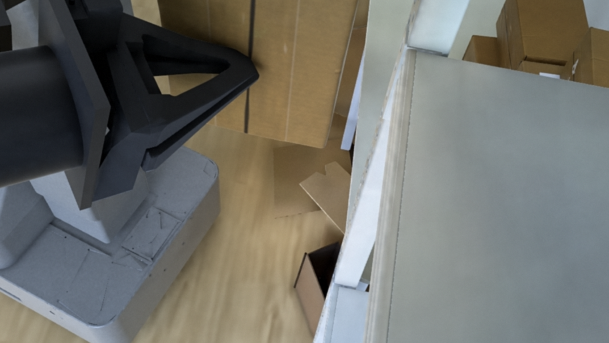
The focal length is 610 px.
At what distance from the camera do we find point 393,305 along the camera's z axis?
0.353m

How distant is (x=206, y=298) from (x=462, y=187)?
1.358 metres

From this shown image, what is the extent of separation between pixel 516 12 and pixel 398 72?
2.004 ft

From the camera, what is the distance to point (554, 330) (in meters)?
0.352

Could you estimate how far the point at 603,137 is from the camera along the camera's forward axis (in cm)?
43.0

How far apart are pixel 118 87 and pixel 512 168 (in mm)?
263

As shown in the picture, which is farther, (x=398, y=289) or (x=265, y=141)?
(x=265, y=141)

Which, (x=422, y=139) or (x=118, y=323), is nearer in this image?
(x=422, y=139)

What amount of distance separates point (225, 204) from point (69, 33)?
1.587 meters

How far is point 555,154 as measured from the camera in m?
0.418

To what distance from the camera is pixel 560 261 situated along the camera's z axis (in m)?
0.375

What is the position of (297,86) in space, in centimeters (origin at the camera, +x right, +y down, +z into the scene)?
(-0.4, -4.8, 34.8)

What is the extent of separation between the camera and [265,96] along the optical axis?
1.185ft

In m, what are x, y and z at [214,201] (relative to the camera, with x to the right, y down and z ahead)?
(-0.239, 0.080, 1.637)

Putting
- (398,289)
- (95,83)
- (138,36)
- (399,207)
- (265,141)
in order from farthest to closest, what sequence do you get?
(265,141), (399,207), (398,289), (138,36), (95,83)

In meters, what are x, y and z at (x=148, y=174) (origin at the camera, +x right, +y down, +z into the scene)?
(-0.394, 0.006, 1.564)

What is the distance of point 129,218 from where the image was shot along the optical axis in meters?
1.499

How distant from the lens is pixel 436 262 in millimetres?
369

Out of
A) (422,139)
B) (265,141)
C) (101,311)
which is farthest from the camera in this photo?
(265,141)

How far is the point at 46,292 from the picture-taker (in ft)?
4.551

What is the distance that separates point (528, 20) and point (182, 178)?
3.047 feet

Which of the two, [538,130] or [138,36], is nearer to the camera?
[138,36]

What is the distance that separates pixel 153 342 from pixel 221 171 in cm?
53.9
